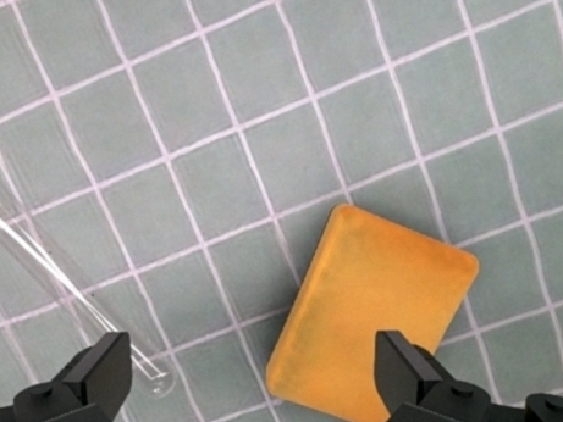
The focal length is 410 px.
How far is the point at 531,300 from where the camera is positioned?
0.221 metres

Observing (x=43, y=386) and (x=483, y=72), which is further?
(x=483, y=72)

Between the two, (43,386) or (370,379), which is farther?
(370,379)

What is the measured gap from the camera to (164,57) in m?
0.200

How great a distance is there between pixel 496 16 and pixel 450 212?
0.093 m

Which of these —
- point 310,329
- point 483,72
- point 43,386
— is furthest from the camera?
point 483,72

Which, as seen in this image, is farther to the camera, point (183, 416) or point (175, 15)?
point (183, 416)

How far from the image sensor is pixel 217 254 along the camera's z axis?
211mm

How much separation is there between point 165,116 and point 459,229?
0.518ft

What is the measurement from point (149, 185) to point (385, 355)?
5.38 inches

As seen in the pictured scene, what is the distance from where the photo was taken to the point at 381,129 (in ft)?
0.683

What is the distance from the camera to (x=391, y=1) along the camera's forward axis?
203mm

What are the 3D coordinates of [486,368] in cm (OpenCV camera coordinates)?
(10.9, 8.5, 22.4)

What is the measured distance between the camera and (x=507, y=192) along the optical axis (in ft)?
0.704

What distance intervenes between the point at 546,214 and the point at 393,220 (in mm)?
75

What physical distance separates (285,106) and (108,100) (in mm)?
86

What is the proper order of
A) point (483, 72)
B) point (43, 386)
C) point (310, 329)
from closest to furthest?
1. point (43, 386)
2. point (310, 329)
3. point (483, 72)

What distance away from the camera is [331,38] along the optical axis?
0.203 meters

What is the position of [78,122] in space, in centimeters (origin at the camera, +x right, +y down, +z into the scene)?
(-10.0, -4.3, 19.9)

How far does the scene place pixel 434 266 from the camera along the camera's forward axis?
18.5cm

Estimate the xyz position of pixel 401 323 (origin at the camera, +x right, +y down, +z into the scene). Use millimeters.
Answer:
(54, 51, 188)

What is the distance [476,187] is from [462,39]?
0.070 metres

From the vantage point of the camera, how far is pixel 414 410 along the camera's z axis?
8.2 centimetres
